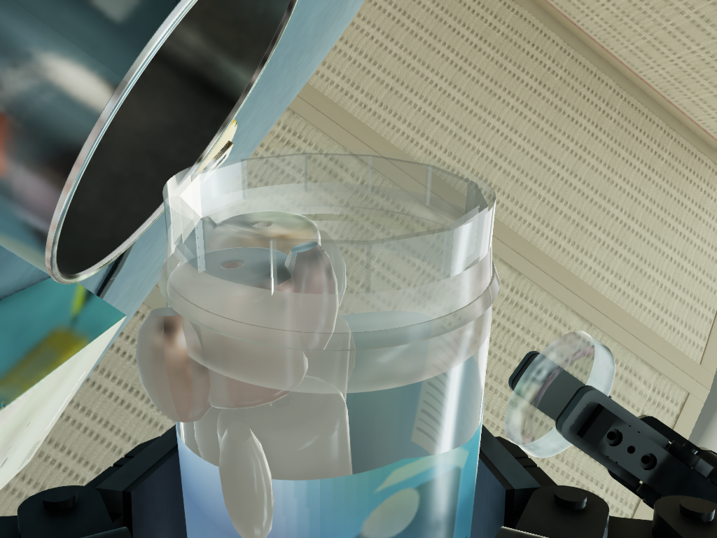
Question: What's the camera's distance to the spot at (580, 64)? Round it. Write numbers in words.
Answer: Five feet.

Question: Any idea how far the spot at (580, 64) is from the translucent rounded lobe at (163, 371)? Round it. Write numbers in words.
Answer: Five feet.

Question: camera distance: the spot at (634, 230) less than the translucent rounded lobe at (163, 371)?
Answer: No.

Question: Tell me how far into the scene the spot at (702, 240) sits, measured from the camera. Round it. Write numbers in words.
Answer: Five feet.

Question: Is the spot at (211, 59) more distant from the camera than 0.9 feet?
Answer: No.

Question: Tell me if the spot at (564, 50) is beyond 8 feet from the camera.
Answer: No.

Question: The spot at (702, 240) and the spot at (561, 494): distance? Round it. Write numbers in words.
Answer: Five feet.

